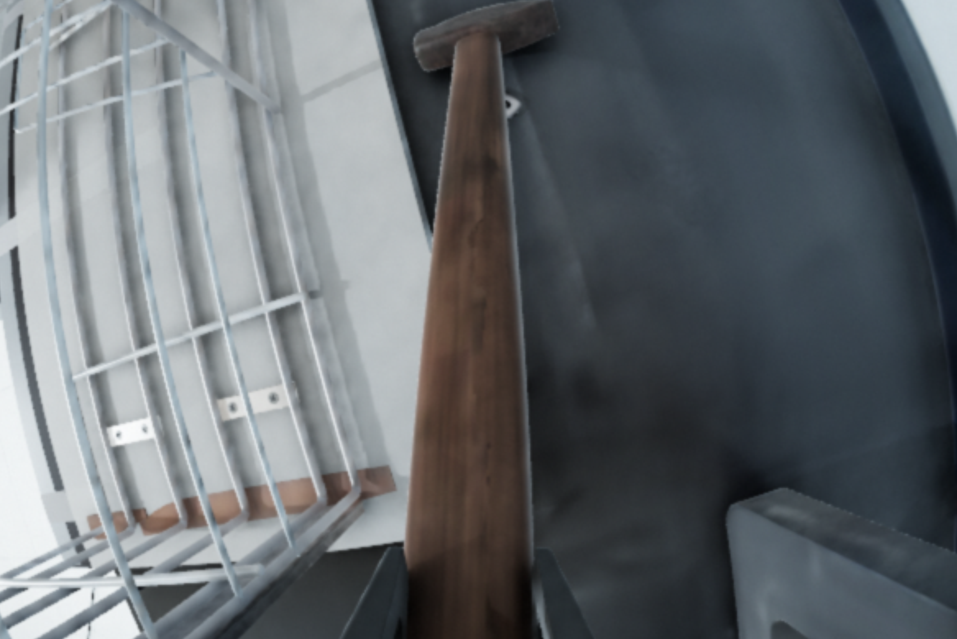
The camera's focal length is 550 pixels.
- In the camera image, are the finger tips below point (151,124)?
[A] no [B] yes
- [B]
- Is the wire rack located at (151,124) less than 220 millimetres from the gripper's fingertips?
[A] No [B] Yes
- [A]
